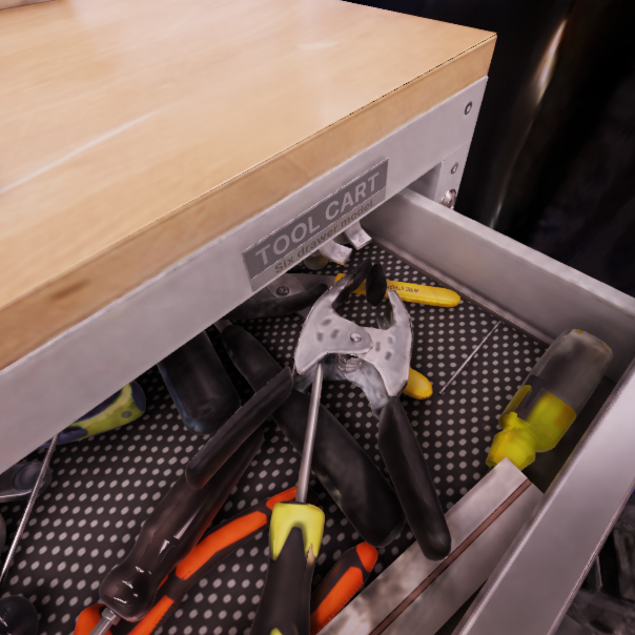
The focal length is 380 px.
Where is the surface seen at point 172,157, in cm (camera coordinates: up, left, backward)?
(6.2, 5.6, -14.7)

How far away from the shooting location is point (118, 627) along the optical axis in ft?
0.478

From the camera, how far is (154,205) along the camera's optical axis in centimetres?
12.9

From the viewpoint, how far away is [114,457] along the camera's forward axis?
0.200 meters

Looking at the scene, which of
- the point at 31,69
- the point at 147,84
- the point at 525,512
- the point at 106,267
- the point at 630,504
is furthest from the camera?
the point at 630,504

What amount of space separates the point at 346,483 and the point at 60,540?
0.137 metres

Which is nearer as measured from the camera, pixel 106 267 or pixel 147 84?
pixel 106 267

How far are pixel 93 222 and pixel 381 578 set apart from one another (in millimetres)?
167

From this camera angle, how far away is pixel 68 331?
0.123m

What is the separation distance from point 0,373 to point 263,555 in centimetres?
12.6

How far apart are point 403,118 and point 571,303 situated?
0.128 metres

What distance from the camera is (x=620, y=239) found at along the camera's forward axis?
2.899 ft

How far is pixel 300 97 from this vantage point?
0.171 metres

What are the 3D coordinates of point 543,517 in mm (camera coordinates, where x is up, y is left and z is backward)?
(-62, -70, -120)

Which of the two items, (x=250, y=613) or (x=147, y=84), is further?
(x=147, y=84)

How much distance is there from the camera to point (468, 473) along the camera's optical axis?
0.184 metres

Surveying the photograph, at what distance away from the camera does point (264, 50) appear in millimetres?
209
